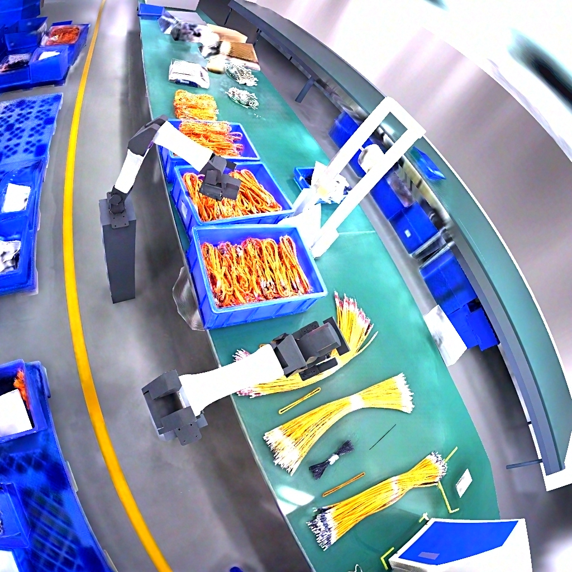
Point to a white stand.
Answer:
(309, 222)

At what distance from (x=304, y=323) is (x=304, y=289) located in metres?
0.151

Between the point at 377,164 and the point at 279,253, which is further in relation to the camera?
the point at 279,253

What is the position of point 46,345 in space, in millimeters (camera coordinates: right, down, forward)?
(-1296, 321, 1212)

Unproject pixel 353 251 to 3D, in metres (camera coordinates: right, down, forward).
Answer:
(0.352, -0.181, 1.504)

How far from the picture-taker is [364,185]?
990mm

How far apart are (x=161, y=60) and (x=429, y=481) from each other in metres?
3.273

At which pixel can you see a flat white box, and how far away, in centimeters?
[190, 76], 167.5 centimeters

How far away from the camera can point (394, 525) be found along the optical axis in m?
0.853

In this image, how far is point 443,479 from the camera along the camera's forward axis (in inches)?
41.23

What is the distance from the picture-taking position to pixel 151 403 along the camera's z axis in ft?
1.490

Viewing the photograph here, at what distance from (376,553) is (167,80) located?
2889mm

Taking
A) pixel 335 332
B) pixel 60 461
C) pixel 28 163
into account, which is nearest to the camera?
pixel 335 332

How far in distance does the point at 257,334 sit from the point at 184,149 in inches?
26.09

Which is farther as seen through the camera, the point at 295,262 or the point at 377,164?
the point at 295,262

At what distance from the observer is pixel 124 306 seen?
1.535m

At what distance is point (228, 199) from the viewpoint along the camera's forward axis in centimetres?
116.2

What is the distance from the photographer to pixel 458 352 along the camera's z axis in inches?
58.35

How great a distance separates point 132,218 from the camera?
103.7 cm
